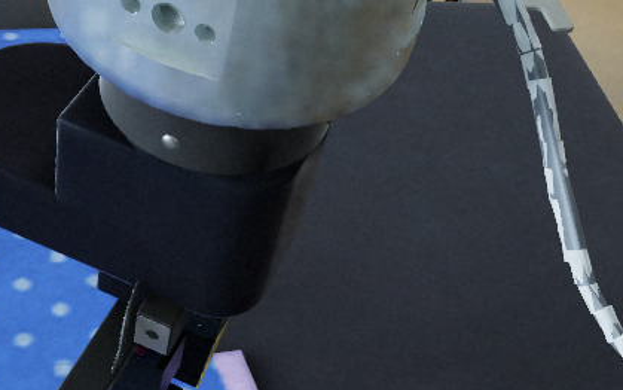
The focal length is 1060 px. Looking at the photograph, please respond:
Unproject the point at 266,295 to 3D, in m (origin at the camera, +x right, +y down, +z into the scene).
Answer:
(-0.023, 0.052, 0.549)

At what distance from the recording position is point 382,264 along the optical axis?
0.577 m

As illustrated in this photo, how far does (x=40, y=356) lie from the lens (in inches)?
19.42

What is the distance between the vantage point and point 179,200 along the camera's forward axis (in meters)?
0.292

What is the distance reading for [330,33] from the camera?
23.5 centimetres

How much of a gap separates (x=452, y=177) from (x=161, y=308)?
349 millimetres

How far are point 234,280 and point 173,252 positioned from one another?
20mm

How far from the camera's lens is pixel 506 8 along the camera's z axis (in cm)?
28.1

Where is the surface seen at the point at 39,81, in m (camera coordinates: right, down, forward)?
(-0.087, -0.036, 0.339)

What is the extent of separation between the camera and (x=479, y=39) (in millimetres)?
759

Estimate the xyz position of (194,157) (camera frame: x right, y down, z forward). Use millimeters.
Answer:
(-31, -10, 279)

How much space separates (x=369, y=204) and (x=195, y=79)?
0.378 metres

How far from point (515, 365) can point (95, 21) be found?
353 mm

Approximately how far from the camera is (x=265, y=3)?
8.85 inches

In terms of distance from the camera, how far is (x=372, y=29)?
242mm

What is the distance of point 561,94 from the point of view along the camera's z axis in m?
0.722
